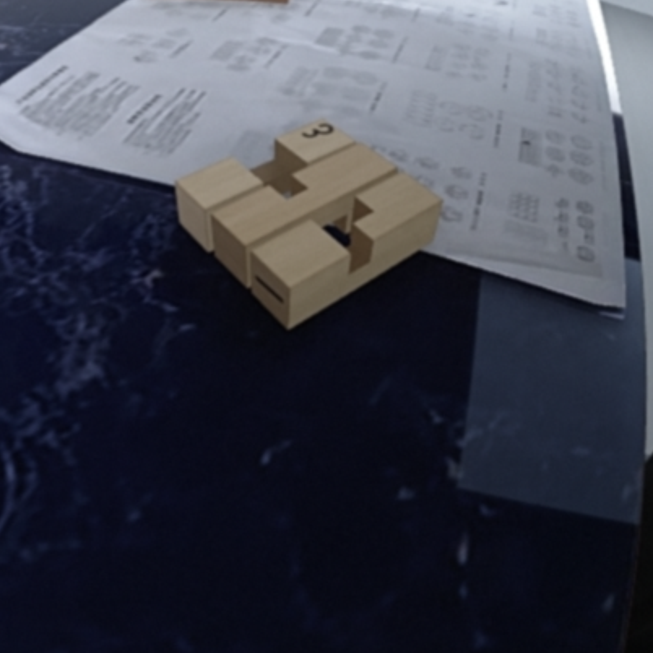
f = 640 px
### Is it the case that the spot at (30, 137) is closer to the camera than the light wood puzzle block located at (203, 189)? Answer yes or no.
no

### Does the spot at (31, 98) lie farther from the camera than the spot at (202, 46)? Answer yes or no.
no

### Estimate, in the real 3D scene, the distance from the light wood puzzle block located at (203, 189) to the spot at (250, 17).
Looks like 0.191 m.

### From where this photo was taken, how far away is the spot at (250, 17)?
Approximately 0.337 m.

### Which one is more distant from the lens: the spot at (319, 51) or the spot at (289, 273)?
The spot at (319, 51), it's more distant.

